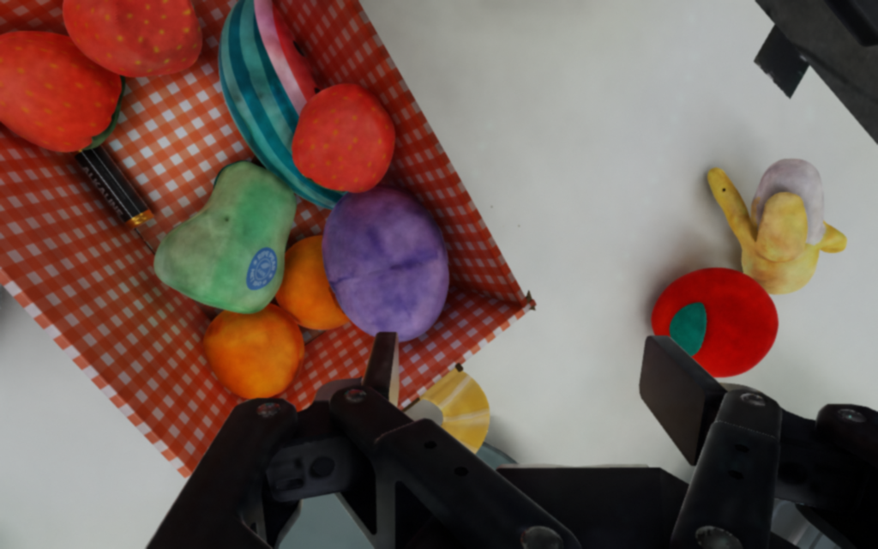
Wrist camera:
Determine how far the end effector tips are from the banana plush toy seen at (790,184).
Roughly 28.9 centimetres
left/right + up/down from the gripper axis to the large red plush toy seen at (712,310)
Right: 16.4 centimetres, down: 5.3 centimetres
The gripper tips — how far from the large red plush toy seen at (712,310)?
Roughly 24.3 centimetres
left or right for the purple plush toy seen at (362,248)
Left
